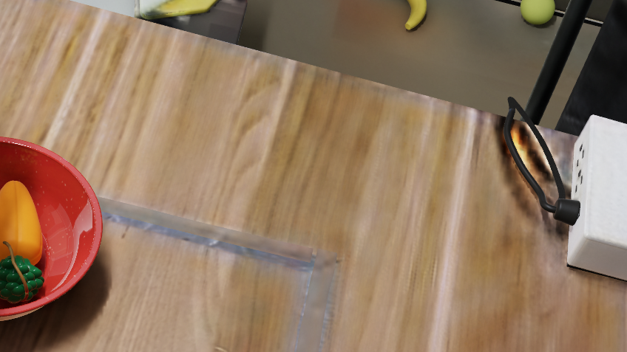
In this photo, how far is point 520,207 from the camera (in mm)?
1182

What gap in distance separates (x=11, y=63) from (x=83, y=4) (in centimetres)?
9.8

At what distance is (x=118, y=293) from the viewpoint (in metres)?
1.052

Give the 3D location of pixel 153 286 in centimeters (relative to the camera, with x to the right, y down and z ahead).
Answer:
(-12.4, 8.6, 106.1)

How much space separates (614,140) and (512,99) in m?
0.116

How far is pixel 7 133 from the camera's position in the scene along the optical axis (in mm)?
1129

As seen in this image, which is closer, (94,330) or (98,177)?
(94,330)

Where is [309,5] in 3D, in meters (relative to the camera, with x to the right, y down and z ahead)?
(-0.008, -0.319, 2.562)

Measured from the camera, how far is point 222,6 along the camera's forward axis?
203.3 cm

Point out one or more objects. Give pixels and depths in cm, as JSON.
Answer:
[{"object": "tennis ball", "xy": [543, 6], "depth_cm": 259.6}, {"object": "toy banana", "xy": [415, 4], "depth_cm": 257.8}, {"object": "orange toy vegetable", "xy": [16, 215], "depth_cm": 102.4}]

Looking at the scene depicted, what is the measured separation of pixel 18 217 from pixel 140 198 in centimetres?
12.0

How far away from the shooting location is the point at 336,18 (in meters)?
2.554

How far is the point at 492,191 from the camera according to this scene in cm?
118.8

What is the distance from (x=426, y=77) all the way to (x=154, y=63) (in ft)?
4.398

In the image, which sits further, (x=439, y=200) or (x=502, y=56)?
(x=502, y=56)

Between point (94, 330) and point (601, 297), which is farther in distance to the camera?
point (601, 297)

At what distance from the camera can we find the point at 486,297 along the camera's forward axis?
111.5 centimetres

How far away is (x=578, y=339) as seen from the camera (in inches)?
43.54
